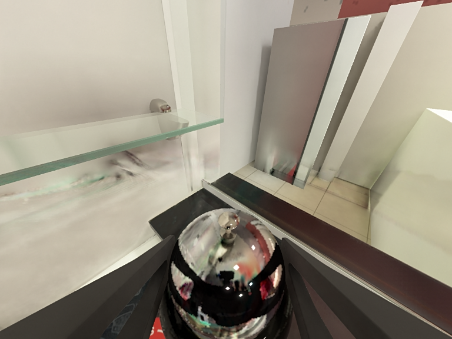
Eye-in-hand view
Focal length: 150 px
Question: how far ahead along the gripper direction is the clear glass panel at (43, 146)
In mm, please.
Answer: 48

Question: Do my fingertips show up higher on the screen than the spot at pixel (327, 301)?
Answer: yes

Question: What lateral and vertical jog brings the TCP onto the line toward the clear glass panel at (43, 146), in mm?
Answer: left: 163 / up: 58

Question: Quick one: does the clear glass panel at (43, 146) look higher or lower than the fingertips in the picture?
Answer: higher

